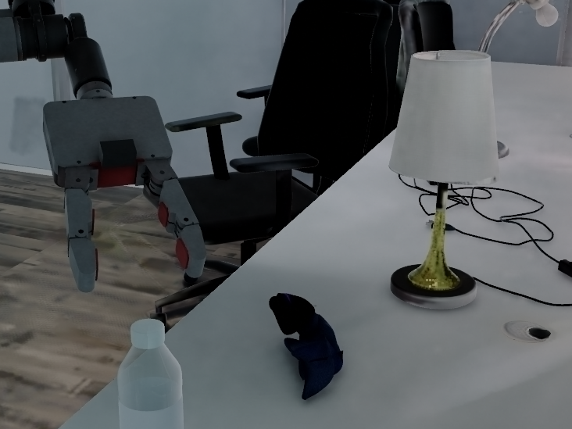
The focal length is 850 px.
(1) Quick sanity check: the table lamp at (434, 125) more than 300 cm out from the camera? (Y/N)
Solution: N
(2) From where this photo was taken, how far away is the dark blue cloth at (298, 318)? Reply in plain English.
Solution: About 114.0 cm.
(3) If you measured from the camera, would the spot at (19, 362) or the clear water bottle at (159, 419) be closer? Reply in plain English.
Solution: Pretty sure it's the clear water bottle at (159, 419).
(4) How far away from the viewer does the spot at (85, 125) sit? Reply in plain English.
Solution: It's roughly 104.4 cm from the lens.
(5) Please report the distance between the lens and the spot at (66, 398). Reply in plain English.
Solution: It's about 241.8 cm away.
